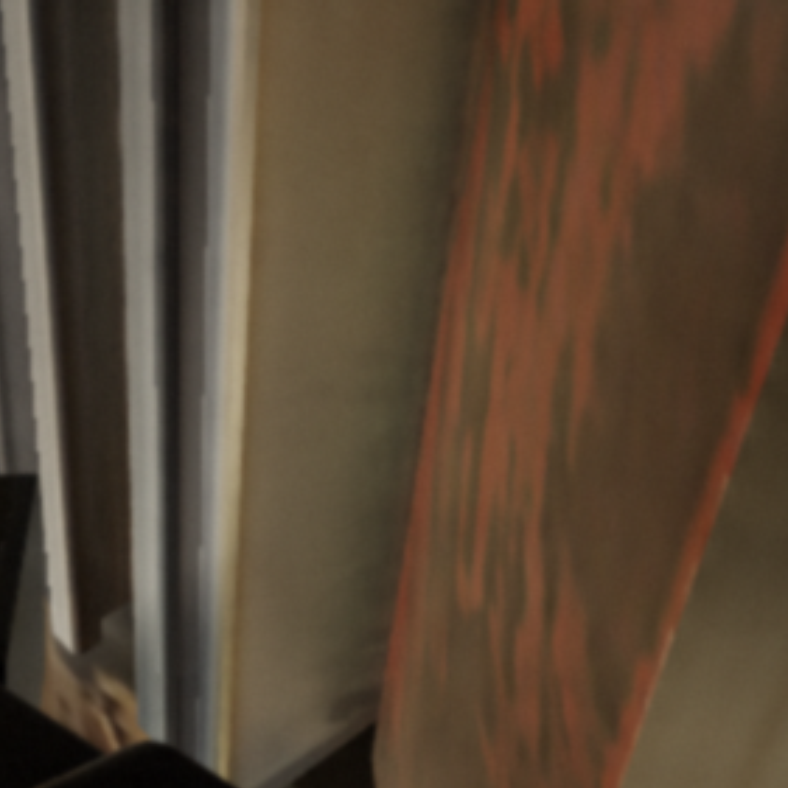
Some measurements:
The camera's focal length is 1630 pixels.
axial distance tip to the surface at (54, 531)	111 mm
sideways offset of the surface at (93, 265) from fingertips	left by 44 mm
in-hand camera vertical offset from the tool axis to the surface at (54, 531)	down by 55 mm
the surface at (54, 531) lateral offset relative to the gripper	left by 53 mm
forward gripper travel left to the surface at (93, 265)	97 mm
